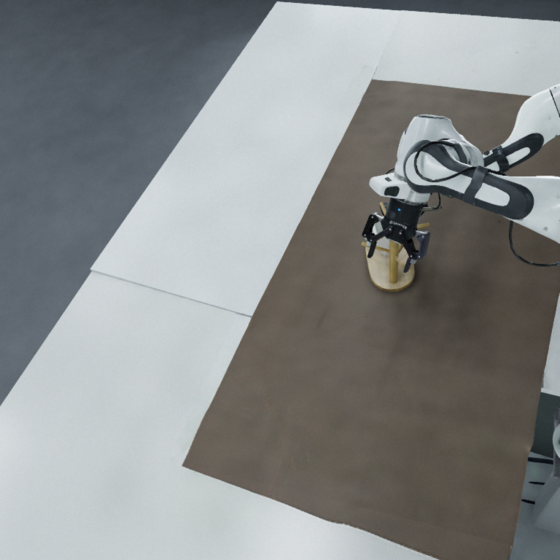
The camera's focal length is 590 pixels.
**Question:** Along the viewing direction, how far away is pixel 278,197 in feet? Number only.
**Answer:** 6.6

**Question:** Report the point-to-point distance between pixel 145,321 and pixel 278,197. Measure in feet. Number only.
**Answer:** 2.0

**Question:** Is it pixel 145,321 or pixel 319,547 that's closer to the camera?
**Answer:** pixel 319,547

**Question:** whats closer to the camera pixel 160,504 or pixel 308,308
**Answer:** pixel 160,504

